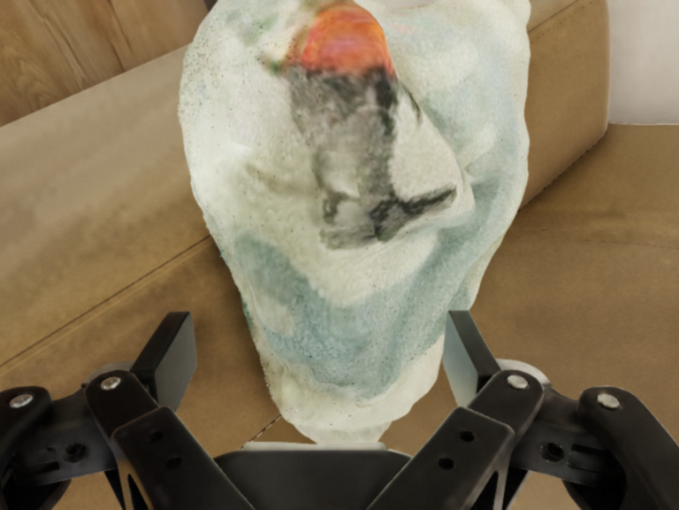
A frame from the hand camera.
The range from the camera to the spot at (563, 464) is 11.2 centimetres.
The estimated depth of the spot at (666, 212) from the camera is 25.2 centimetres.
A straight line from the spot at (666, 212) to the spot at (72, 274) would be 28.8 centimetres long.
